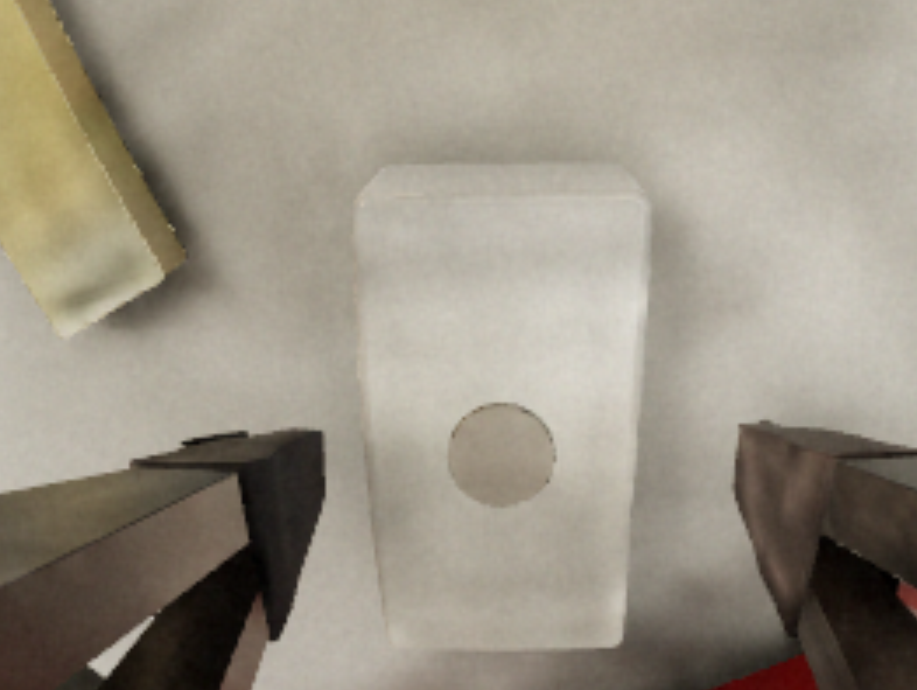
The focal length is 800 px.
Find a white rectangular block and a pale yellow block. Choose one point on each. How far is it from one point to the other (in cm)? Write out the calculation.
White rectangular block: pixel (547, 471), depth ≈ 11.0 cm
Pale yellow block: pixel (85, 253), depth ≈ 11.2 cm
Gap across the image ≈ 7.8 cm
Depth gap = 11.2 − 11.0 = 0.2 cm
Total distance = √(gap across the image² + depth gap²) = √(7.8² + 0.2²) = 7.8 cm
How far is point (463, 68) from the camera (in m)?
0.11
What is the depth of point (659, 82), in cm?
11.5
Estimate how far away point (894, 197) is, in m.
0.12
